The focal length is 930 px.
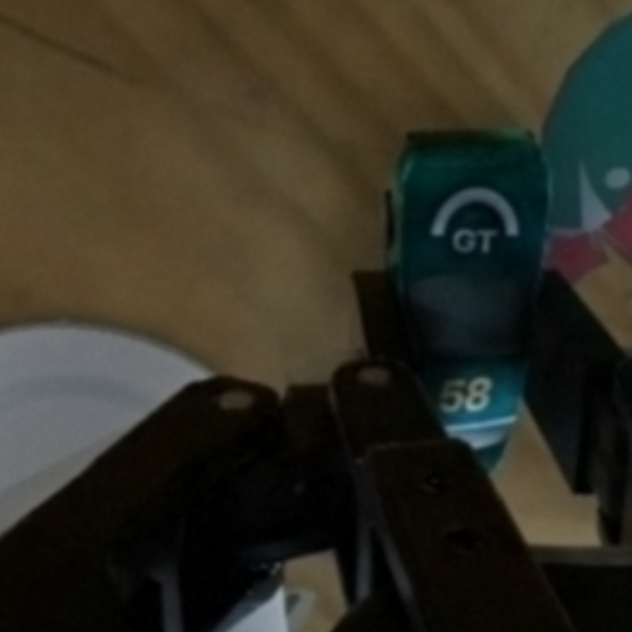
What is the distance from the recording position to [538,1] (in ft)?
0.504

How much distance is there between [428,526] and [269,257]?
0.329 ft

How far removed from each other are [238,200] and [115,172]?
2.4 centimetres

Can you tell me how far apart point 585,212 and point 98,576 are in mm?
123

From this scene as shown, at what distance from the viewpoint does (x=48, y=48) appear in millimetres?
154

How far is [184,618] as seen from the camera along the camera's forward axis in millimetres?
117

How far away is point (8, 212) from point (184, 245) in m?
0.035

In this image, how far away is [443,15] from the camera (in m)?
0.154

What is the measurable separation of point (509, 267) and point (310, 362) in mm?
38

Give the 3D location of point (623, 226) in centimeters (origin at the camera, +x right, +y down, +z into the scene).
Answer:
(5.9, -1.8, 18.3)

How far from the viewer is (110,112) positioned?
6.40 inches

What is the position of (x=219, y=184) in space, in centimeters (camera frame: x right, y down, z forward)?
(-1.8, -2.5, 17.3)

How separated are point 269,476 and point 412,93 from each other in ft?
0.254

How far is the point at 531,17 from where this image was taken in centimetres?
15.5

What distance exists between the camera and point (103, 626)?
0.084 metres

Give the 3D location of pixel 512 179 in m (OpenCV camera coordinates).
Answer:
(0.030, -0.022, 0.146)

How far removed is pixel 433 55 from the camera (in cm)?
15.9

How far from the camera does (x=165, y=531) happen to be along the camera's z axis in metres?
0.102
